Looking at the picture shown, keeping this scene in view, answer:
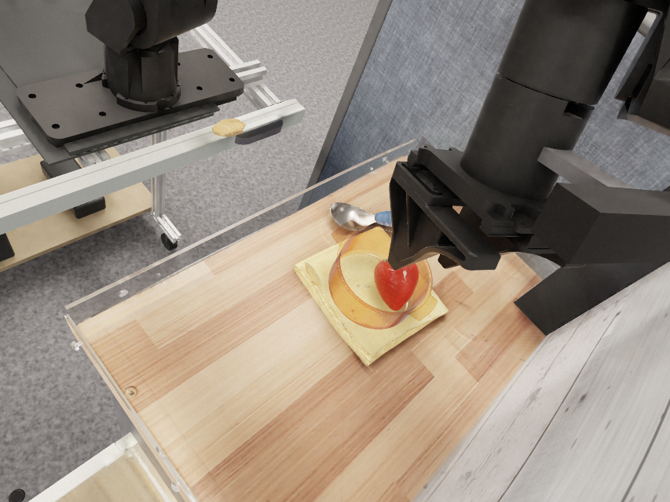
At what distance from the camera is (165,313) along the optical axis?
0.363 metres

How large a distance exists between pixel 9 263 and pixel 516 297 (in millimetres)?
861

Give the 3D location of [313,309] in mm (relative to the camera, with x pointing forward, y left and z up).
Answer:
(404, 18, -51)

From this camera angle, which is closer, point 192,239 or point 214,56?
point 214,56

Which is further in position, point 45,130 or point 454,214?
point 45,130

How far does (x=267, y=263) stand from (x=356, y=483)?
7.52 inches

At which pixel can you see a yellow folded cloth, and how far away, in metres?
(366, 340), 0.392 metres

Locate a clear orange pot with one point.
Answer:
[363,238]

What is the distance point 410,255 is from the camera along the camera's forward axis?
33.0 cm

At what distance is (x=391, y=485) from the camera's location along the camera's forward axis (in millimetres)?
343

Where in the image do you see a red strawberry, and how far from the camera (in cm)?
[386, 281], 39.6 cm

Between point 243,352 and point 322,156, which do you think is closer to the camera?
point 243,352

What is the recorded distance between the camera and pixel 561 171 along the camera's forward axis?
0.234 metres

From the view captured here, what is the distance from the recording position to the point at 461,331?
0.438 metres

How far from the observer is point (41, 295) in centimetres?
93.1

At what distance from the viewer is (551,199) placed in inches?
7.78

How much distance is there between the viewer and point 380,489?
33.9 centimetres

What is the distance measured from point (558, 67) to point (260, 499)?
1.030 ft

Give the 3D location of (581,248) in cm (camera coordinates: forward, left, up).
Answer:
(18.6, -10.1, 0.1)

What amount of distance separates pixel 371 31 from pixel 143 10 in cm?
30.2
